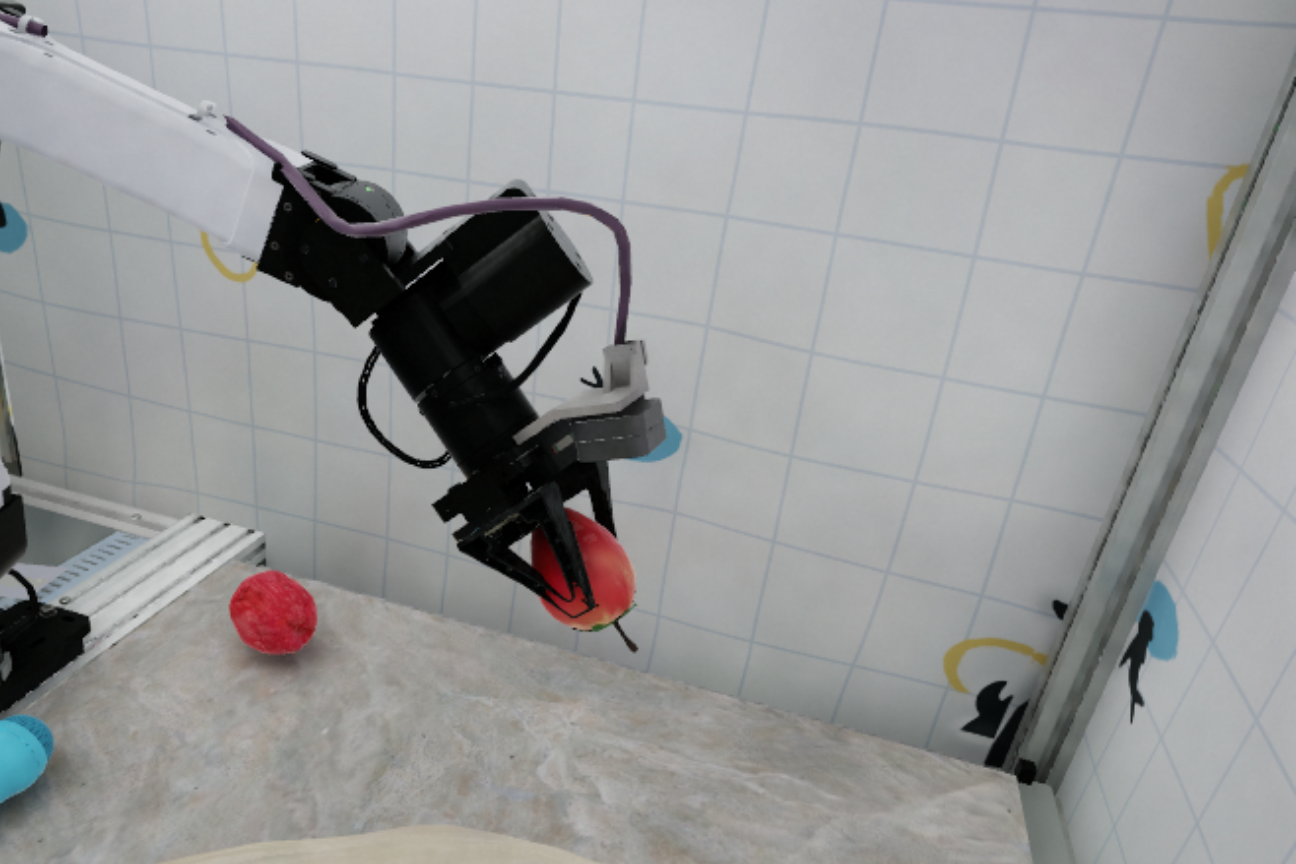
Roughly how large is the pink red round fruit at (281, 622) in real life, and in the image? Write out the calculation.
Physical size ≈ 7.1 cm
Opposite edges: (241, 582), (304, 645)
Size in pixels = √((304 - 241)² + (645 - 582)²) = 89 px
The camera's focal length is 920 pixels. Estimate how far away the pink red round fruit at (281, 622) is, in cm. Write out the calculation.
Depth = focal length × physical size / size in pixels = 920 × 7.1 / 89 = 73.4 cm
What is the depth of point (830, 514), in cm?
73.4
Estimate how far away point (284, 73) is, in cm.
74.2
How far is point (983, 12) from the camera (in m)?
0.575
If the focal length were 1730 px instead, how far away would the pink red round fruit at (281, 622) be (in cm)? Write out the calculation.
Depth = focal length × physical size / size in pixels = 1730 × 7.1 / 89 = 138.0 cm
